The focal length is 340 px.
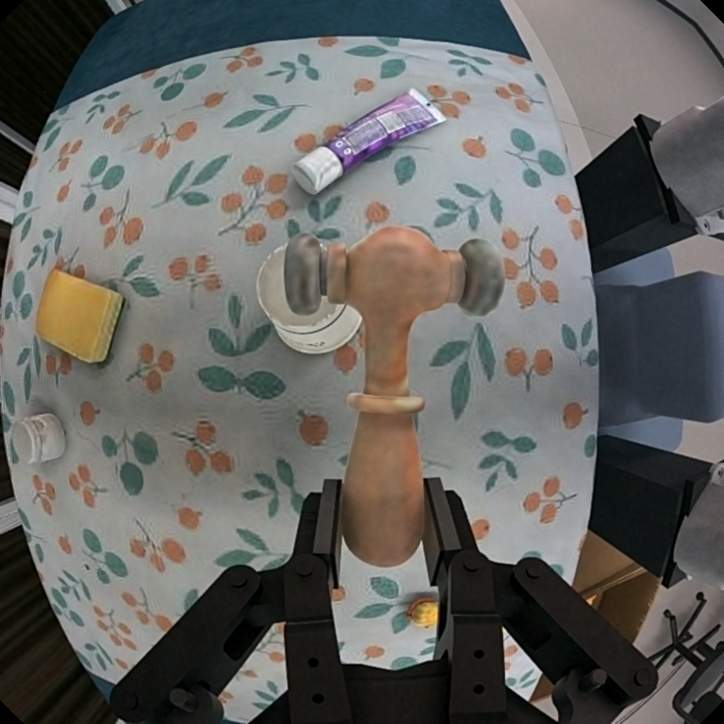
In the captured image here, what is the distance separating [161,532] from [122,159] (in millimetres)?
406

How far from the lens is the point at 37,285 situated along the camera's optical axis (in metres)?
0.269

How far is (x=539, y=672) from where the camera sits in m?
0.275

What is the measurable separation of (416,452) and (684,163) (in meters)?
0.482

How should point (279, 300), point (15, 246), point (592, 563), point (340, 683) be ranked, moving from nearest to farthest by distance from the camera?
point (340, 683) < point (279, 300) < point (15, 246) < point (592, 563)

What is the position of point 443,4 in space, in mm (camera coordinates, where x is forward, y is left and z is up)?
(283, -116, 510)

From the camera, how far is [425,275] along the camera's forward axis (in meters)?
0.106

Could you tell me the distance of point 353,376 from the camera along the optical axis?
0.274 meters

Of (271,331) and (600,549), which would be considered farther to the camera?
(600,549)

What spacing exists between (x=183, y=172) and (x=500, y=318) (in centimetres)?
33.5

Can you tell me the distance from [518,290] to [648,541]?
0.431m

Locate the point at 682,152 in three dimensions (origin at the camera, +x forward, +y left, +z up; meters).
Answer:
(0.228, -0.394, 0.258)

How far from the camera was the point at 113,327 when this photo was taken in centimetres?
26.2

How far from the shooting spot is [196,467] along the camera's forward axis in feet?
0.890

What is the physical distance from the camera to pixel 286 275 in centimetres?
10.6

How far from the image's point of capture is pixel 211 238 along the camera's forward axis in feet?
0.897

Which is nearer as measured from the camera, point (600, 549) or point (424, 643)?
point (424, 643)

